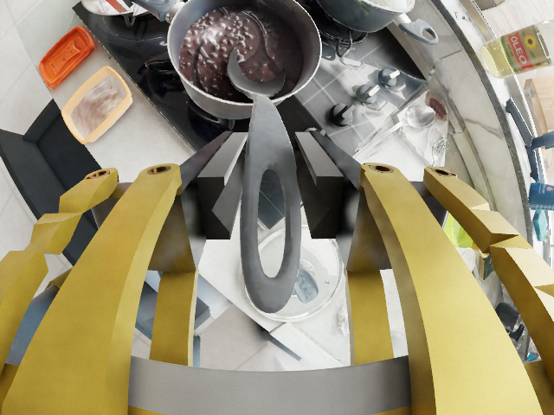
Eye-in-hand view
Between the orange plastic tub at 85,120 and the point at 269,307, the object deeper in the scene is the orange plastic tub at 85,120.
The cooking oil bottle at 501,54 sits 24.6 cm from the camera.
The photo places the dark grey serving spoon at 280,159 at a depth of 11.9 cm.
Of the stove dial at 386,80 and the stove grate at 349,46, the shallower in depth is the stove grate.
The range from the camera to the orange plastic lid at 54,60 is 24.7 cm.
